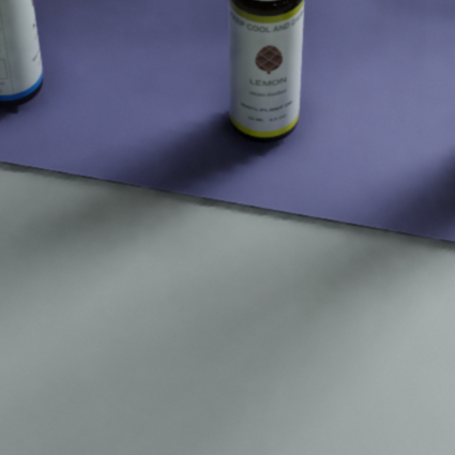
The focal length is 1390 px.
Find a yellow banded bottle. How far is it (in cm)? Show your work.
Position in the image: (270, 85)
Edges: (229, 59), (301, 61)
Size in pixels = sqrt((301 - 229)^2 + (61 - 59)^2) = 72 px
True size: about 2.3 cm
Distance = focal length * true size / size in pixels = 1390 * 2.3 / 72 = 44.4 cm
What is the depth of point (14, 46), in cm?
45.7
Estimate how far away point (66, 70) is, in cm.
49.2
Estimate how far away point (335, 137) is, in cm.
46.7
